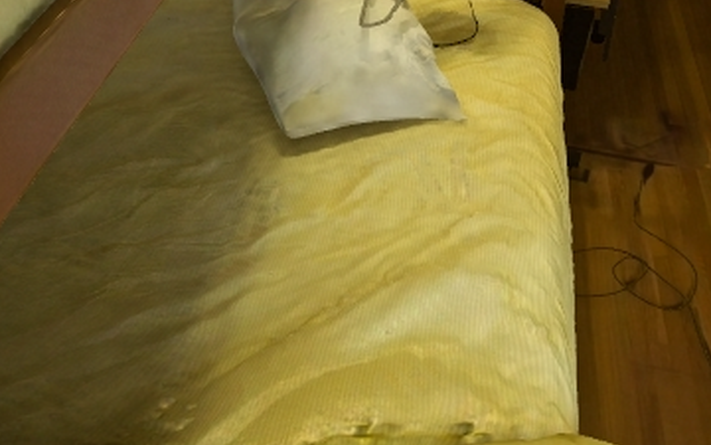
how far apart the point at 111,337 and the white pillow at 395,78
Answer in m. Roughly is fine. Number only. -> 0.8
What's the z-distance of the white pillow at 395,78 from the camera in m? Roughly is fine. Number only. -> 1.7
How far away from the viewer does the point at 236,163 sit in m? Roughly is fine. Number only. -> 1.7
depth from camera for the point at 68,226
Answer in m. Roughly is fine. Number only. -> 1.6
